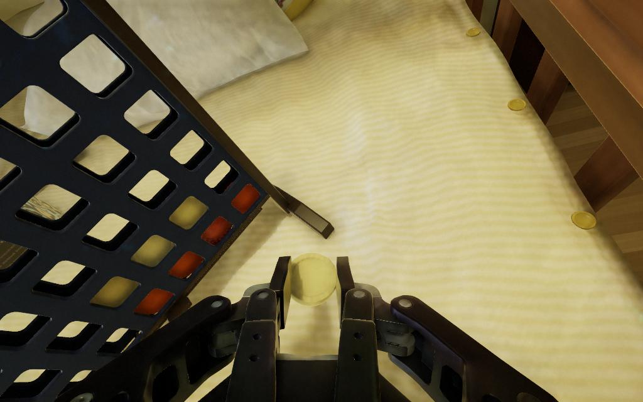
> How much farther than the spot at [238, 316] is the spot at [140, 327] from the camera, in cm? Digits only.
9.9
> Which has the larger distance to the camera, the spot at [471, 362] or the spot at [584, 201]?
spot at [584, 201]
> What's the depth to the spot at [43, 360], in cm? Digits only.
17.5
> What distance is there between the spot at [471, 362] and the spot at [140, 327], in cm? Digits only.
23.0
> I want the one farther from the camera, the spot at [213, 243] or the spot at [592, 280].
spot at [213, 243]
